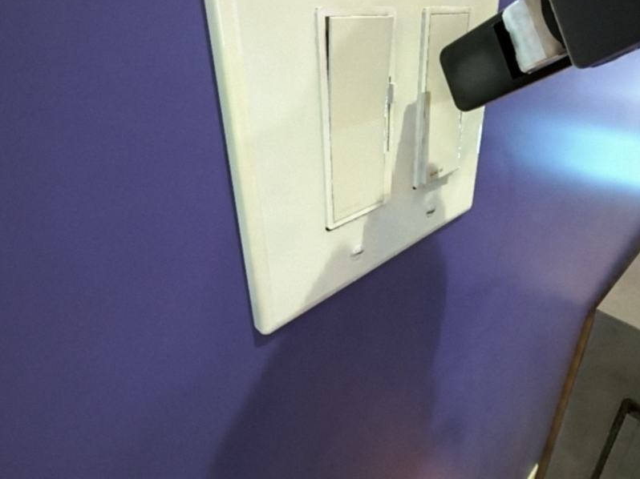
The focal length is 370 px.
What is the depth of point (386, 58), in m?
0.116
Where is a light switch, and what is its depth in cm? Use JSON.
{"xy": [361, 84], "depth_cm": 11.3}
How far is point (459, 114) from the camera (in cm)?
15.6
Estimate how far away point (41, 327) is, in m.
0.082
